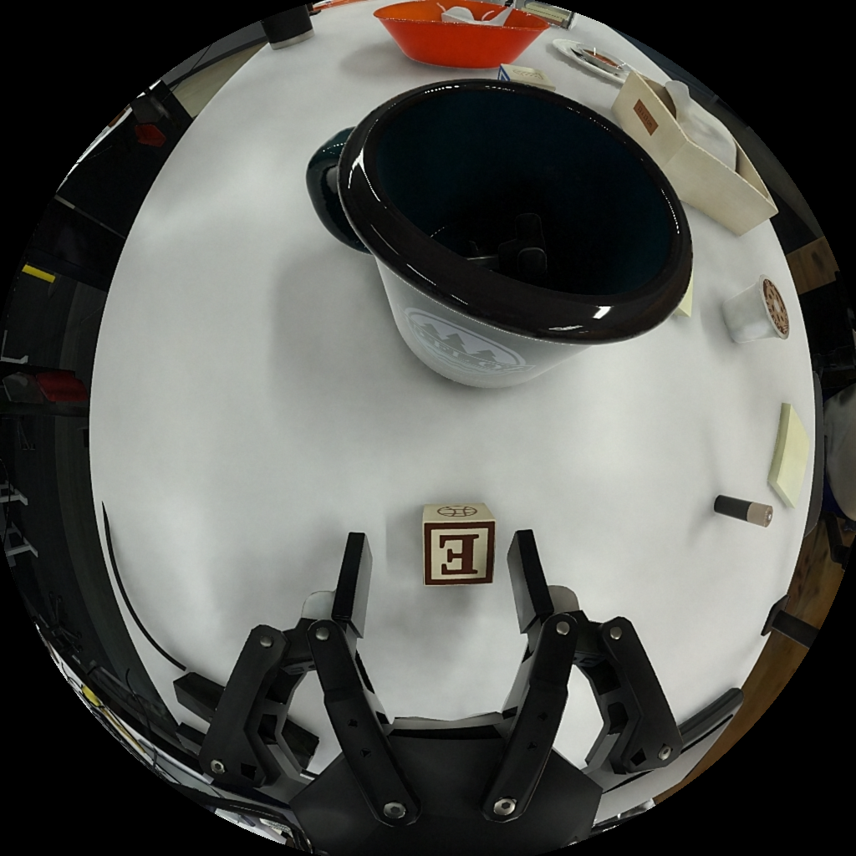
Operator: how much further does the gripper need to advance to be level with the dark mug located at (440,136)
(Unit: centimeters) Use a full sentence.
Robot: The remaining forward travel before the fingers are even with the dark mug located at (440,136) is 4.2 cm.
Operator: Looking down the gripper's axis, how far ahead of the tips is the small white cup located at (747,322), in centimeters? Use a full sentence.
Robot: The approach-axis offset between the TCP and the small white cup located at (747,322) is 6.4 cm.
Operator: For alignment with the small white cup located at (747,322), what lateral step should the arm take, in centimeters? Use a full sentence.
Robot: The TCP must translate sideways to align with the small white cup located at (747,322), by 21.9 cm right.
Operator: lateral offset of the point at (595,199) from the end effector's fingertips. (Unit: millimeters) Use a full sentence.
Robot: With respect to the gripper tips, the lateral displacement of the point at (595,199) is 60 mm right.
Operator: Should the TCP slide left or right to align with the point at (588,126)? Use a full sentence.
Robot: With the gripper as reference, the point at (588,126) sits to the right.
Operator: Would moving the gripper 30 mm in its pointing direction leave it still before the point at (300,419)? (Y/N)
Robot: Y
